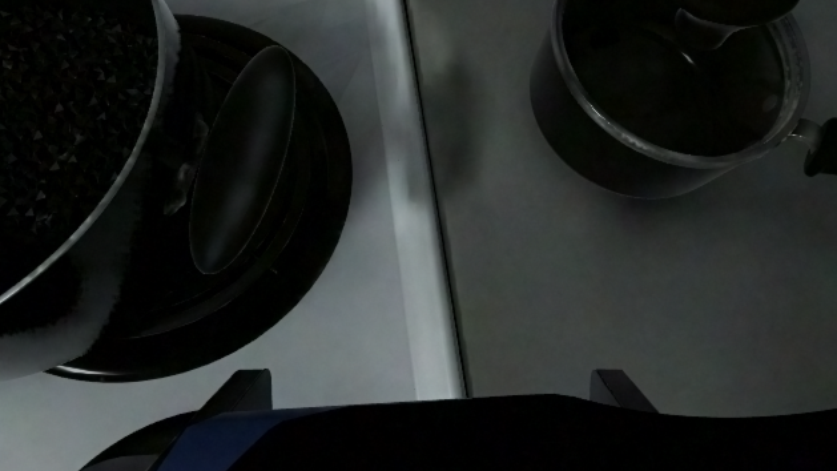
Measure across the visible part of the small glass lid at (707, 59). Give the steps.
True size ≈ 15.0 cm
Endpoints: (552, 10), (808, 92)
Apparent size = sqrt((808 - 552)^2 + (92 - 10)^2) = 269 px
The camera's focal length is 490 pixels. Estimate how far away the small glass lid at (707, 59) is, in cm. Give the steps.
Depth = focal length * true size / apparent size = 490 * 15.0 / 269 = 27.3 cm
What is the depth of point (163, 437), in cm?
25.7
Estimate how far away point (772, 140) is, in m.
0.26
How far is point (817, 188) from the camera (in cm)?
34.7
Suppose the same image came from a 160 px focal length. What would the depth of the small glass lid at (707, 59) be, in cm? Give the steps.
Depth = focal length * true size / apparent size = 160 * 15.0 / 269 = 8.9 cm
